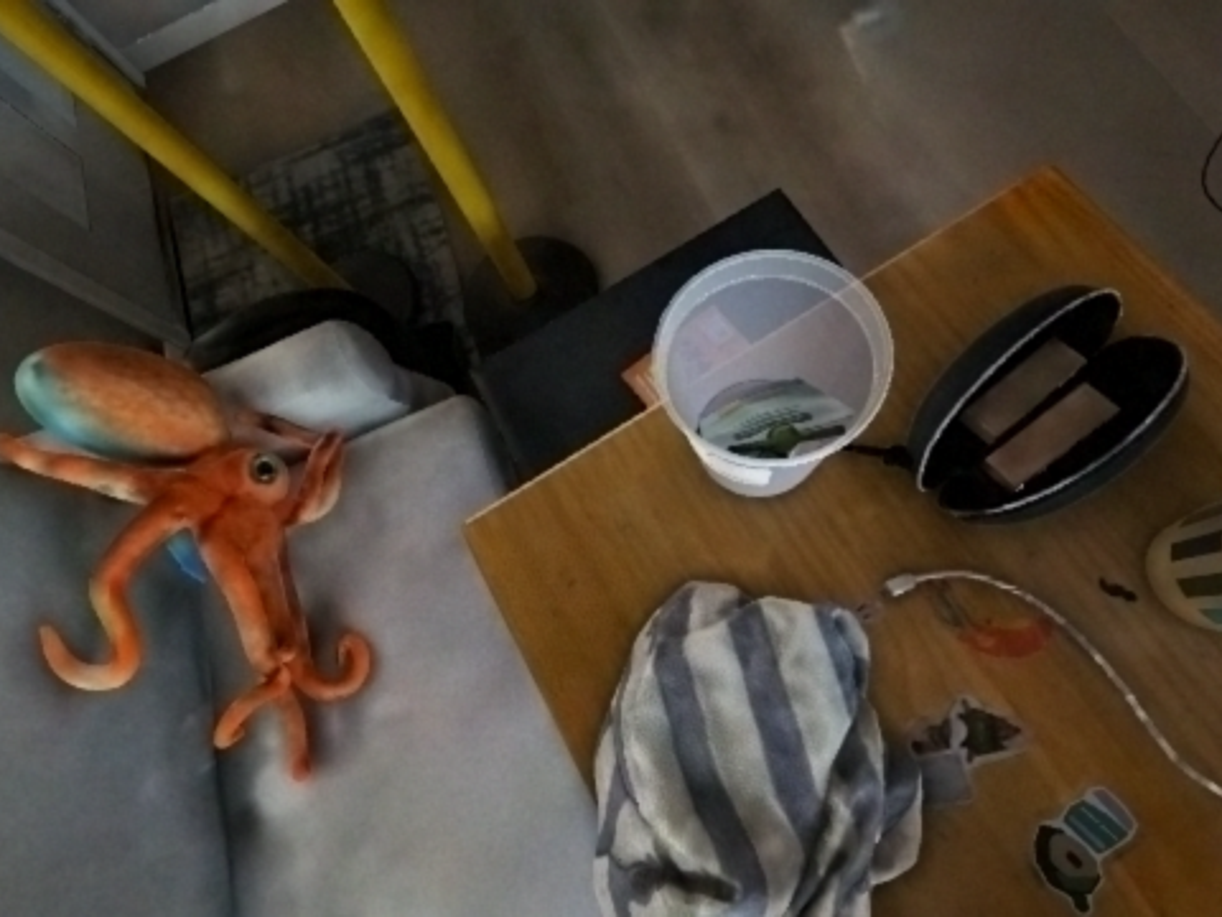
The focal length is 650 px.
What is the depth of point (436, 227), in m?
1.70
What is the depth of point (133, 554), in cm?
82.9
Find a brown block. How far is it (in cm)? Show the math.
Location: (1088, 403)
Edge pixels: (995, 479), (1104, 394)
Size in pixels = sqrt((1104 - 995)^2 + (479 - 394)^2) = 138 px
Physical size: about 7.9 cm
Distance from the camera = focal length * physical size / size in pixels = 650 * 7.9 / 138 = 37.2 cm
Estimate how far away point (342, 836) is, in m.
0.93
